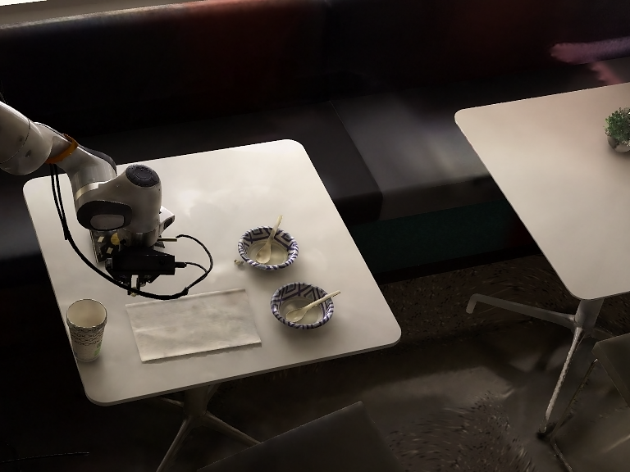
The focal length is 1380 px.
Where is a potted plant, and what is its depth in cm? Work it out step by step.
Position in the image: (614, 136)
Endpoints: (616, 110), (616, 150)
Size in pixels = 150 − 110 = 40 px
True size ≈ 11.0 cm
Distance from the camera = focal length × true size ÷ size in pixels = 1380 × 11.0 ÷ 40 = 379.5 cm
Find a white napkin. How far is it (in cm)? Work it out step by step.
Position in the image: (181, 315)
Endpoints: (133, 333), (252, 313)
Size in pixels = √((252 − 133)² + (333 − 313)²) = 121 px
True size ≈ 28.6 cm
Distance from the camera = focal length × true size ÷ size in pixels = 1380 × 28.6 ÷ 121 = 326.2 cm
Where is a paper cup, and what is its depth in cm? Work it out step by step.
Position in the image: (92, 320)
Endpoints: (66, 315), (107, 315)
Size in pixels = 107 − 66 = 41 px
True size ≈ 8.9 cm
Distance from the camera = focal length × true size ÷ size in pixels = 1380 × 8.9 ÷ 41 = 299.6 cm
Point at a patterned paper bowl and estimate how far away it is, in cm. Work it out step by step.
Position in the image: (260, 235)
Endpoints: (237, 248), (298, 248)
Size in pixels = 298 − 237 = 61 px
True size ≈ 15.0 cm
Distance from the camera = focal length × true size ÷ size in pixels = 1380 × 15.0 ÷ 61 = 339.3 cm
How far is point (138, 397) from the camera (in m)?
3.07
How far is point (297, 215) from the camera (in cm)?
355.2
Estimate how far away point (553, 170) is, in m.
3.79
